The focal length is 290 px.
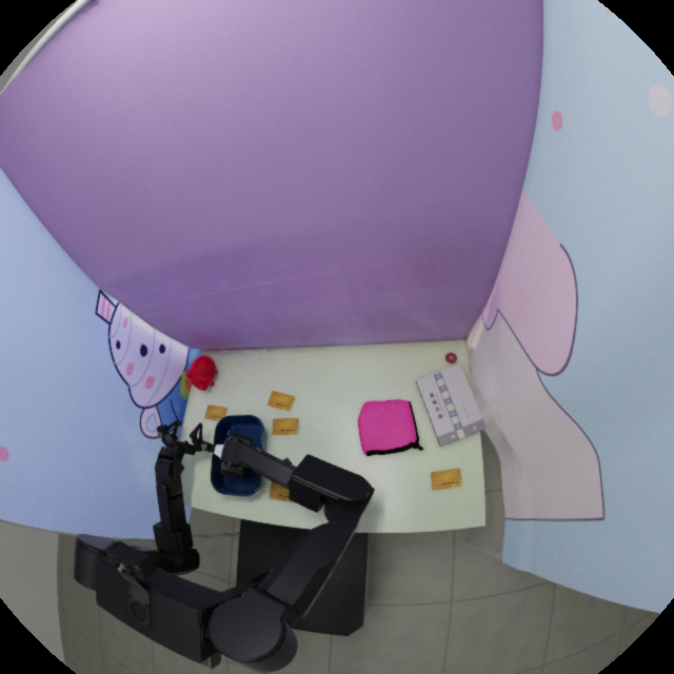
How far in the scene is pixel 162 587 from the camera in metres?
0.31

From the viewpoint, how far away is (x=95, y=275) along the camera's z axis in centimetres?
57.1

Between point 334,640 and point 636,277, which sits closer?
point 636,277

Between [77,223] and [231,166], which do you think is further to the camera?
[77,223]

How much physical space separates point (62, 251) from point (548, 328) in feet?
3.44

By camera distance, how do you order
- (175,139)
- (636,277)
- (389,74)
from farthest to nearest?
(175,139) > (389,74) > (636,277)

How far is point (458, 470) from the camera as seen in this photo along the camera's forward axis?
0.72 metres

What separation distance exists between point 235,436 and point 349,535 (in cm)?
47.6

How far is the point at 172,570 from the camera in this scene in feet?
1.78

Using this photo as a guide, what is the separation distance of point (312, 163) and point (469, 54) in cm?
29.9

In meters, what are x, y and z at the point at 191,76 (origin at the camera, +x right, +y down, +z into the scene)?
(-0.206, -0.367, 0.260)

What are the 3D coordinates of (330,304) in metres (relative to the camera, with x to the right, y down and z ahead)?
(-0.017, -0.081, 0.734)

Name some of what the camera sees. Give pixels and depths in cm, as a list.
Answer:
- light grey rectangular slab (453, 423): 79.0 cm
- wood-patterned card (442, 477): 72.1 cm
- red toy pig (206, 367): 96.1 cm
- pink cloth (387, 434): 81.3 cm

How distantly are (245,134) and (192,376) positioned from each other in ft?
2.69

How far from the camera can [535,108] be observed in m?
0.28

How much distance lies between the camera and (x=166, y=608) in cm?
26.5

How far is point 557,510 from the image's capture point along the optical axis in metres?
0.44

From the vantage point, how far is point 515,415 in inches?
21.73
